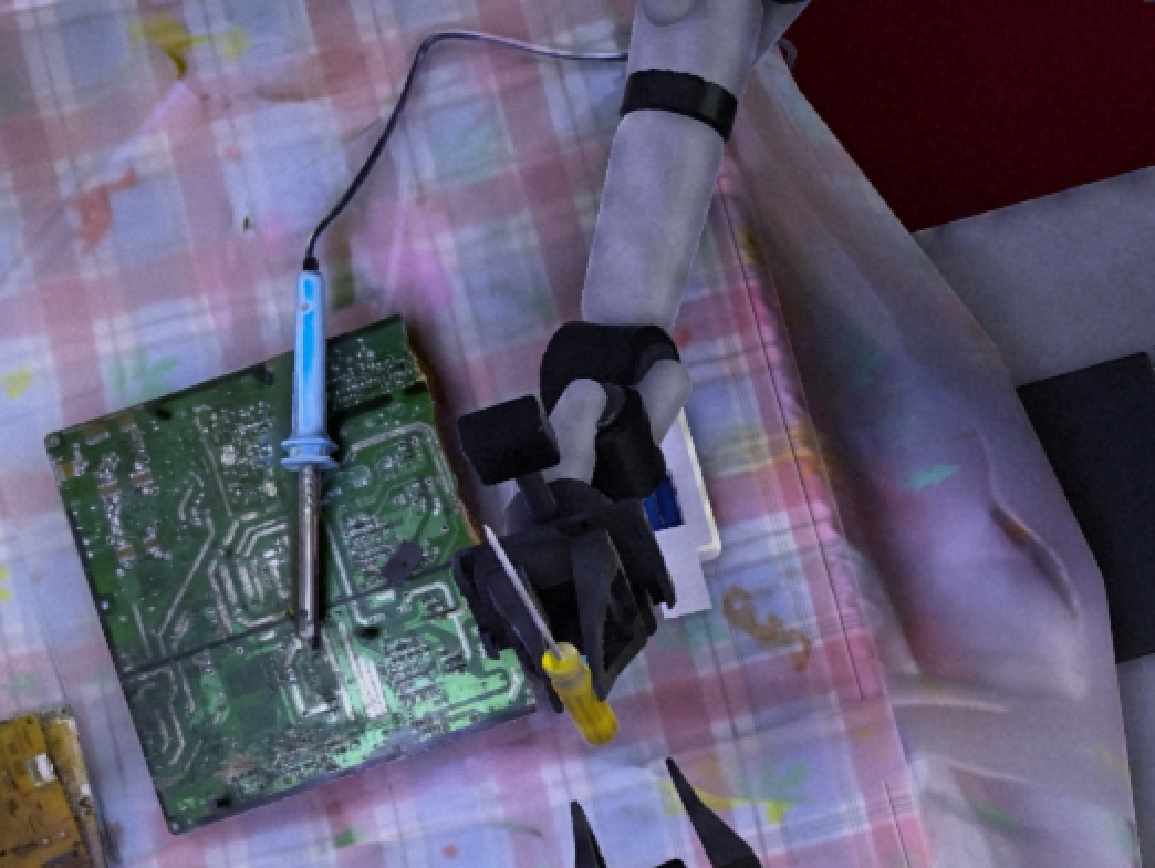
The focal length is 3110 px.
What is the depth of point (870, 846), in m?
1.765
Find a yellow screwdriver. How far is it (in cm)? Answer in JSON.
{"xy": [571, 687], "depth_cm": 149.6}
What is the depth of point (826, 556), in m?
1.815
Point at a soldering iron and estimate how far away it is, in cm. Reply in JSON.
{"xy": [310, 364], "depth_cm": 178.9}
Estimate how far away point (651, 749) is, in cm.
179.4
